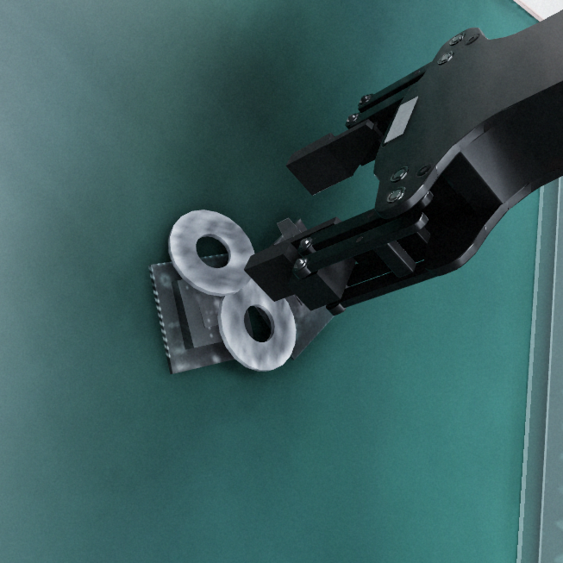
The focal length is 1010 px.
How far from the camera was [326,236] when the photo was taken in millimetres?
295

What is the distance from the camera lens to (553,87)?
24.7cm

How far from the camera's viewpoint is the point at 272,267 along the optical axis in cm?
31.4

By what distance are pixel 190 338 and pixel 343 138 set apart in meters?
0.09

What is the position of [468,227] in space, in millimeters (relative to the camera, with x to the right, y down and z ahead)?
(50, -15, 273)

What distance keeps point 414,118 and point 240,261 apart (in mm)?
100

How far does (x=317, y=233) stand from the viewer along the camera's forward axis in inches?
11.85

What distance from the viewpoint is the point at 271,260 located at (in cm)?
31.2

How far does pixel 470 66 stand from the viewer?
29.2 centimetres

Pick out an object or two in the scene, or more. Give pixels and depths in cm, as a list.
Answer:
- flat ring [201,281]: 35.5 cm

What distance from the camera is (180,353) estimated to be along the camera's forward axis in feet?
1.16

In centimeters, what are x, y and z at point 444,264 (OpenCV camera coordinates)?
(4.3, -0.5, 26.8)

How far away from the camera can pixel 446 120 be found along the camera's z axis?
27.6cm

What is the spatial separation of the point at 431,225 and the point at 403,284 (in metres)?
0.02

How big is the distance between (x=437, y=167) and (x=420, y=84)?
5.8cm
